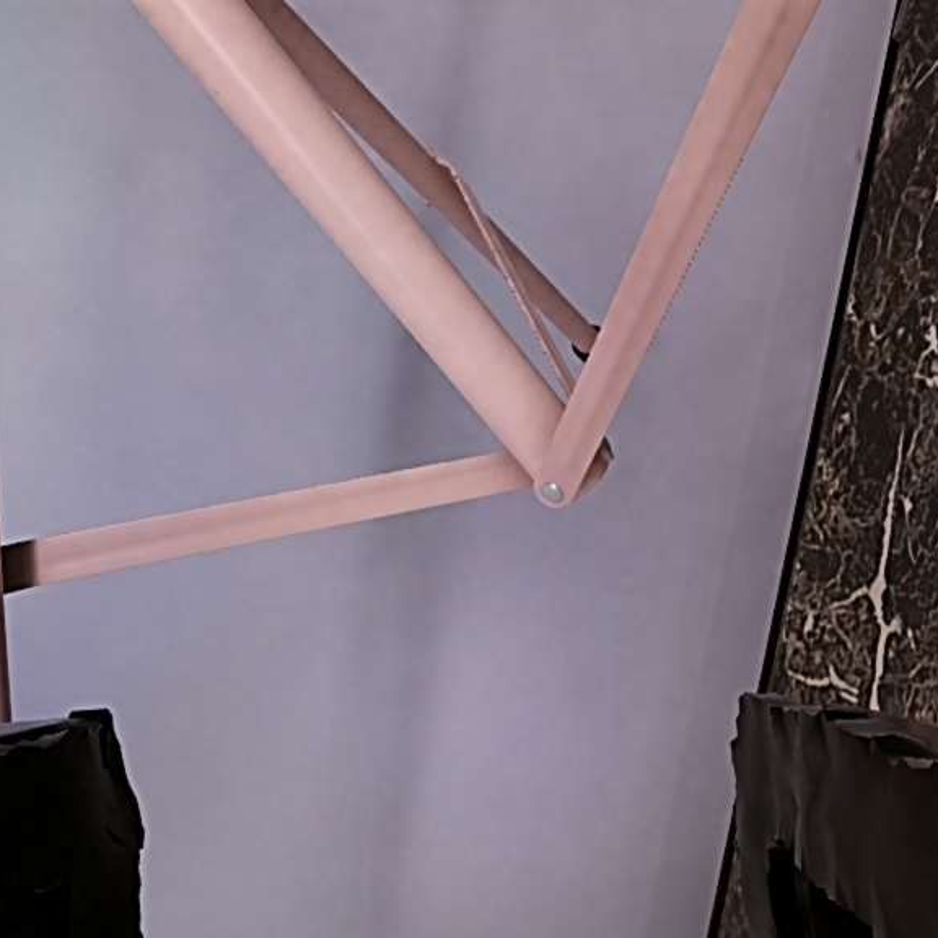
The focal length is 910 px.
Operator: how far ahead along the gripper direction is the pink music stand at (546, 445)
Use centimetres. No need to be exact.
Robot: 16
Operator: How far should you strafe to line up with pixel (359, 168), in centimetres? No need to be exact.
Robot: 3 left
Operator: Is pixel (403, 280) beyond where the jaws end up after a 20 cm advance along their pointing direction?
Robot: No.
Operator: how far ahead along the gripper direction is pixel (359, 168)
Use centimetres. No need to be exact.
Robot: 15
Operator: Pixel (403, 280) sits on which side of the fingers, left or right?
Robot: left
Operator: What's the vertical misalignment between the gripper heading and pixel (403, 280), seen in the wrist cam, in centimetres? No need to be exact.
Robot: 3 up
